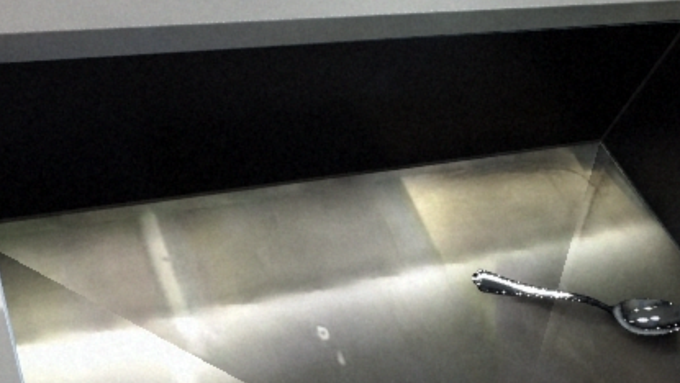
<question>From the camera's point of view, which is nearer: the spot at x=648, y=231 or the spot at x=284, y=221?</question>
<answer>The spot at x=284, y=221</answer>
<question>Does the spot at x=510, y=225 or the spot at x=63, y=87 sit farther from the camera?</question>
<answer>The spot at x=510, y=225</answer>
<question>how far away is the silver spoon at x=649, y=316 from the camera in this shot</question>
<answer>68.4 cm</answer>
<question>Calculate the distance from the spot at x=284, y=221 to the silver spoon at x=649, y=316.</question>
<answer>29.4 cm</answer>
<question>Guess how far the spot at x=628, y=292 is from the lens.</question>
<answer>70.2 cm</answer>
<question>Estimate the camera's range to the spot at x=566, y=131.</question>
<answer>77.8 cm</answer>
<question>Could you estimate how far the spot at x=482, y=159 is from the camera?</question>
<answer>75.2 cm</answer>
